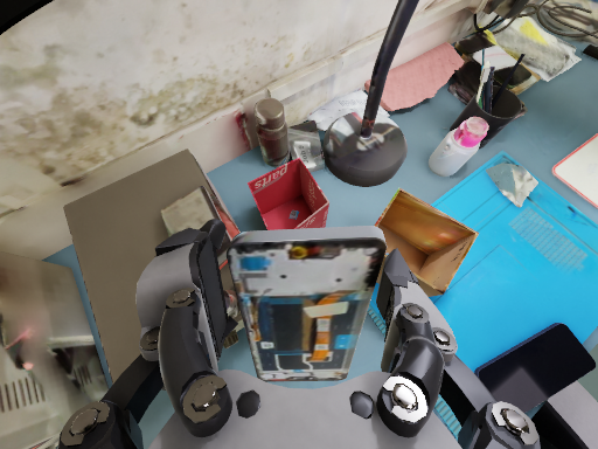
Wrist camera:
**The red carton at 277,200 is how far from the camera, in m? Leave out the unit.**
0.452

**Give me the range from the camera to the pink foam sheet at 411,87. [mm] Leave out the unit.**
557

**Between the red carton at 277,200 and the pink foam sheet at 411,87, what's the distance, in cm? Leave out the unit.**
41.7

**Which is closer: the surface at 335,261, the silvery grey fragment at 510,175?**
surface at 335,261

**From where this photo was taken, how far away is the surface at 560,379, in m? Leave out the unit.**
0.355

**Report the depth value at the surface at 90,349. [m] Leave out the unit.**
0.377

